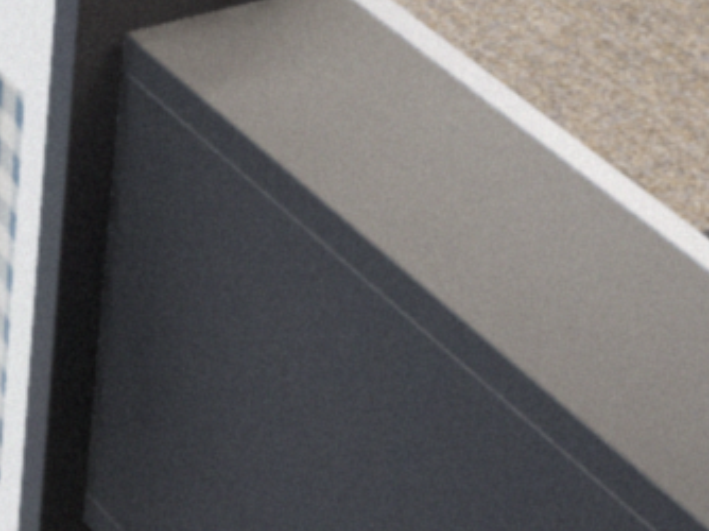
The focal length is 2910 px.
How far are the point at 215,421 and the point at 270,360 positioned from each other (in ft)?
0.115

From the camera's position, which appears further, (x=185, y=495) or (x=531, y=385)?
(x=185, y=495)

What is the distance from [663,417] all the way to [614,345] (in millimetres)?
25

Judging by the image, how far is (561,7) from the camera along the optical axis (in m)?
2.872

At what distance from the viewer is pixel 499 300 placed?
0.611m

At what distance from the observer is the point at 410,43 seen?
699 millimetres

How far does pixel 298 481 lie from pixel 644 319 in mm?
104

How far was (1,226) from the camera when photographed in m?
0.795

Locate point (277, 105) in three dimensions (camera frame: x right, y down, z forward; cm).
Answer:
(-1.8, -3.7, 66.7)

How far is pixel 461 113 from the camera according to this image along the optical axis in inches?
26.53

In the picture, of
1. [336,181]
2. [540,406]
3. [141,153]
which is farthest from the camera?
[141,153]

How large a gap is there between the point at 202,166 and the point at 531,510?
126 millimetres

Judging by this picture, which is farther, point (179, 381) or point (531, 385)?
point (179, 381)

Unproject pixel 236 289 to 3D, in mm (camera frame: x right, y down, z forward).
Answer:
(-27, 6, 675)

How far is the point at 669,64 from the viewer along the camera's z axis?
2801mm

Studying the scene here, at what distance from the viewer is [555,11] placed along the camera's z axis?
9.392 feet

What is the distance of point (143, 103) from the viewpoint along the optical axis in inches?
27.08

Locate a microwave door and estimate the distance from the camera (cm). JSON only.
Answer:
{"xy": [487, 88], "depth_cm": 68.5}
